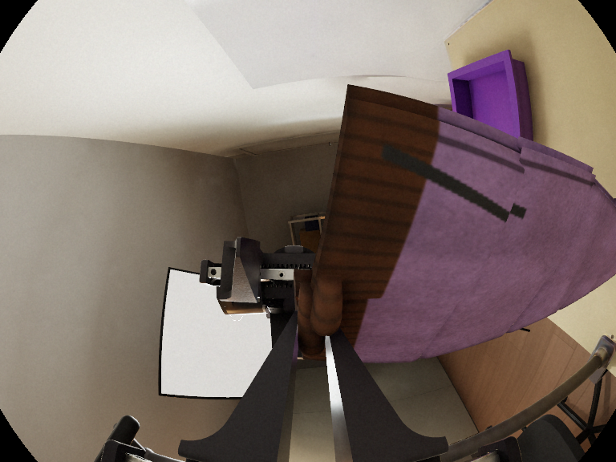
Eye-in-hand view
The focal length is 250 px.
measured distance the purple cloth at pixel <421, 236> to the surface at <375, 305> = 4cm.
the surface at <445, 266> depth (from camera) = 10cm.
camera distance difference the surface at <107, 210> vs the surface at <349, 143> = 93cm.
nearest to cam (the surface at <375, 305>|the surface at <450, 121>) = The surface at <450, 121>.
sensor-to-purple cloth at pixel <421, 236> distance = 9cm.
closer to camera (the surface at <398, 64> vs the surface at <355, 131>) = The surface at <355, 131>.
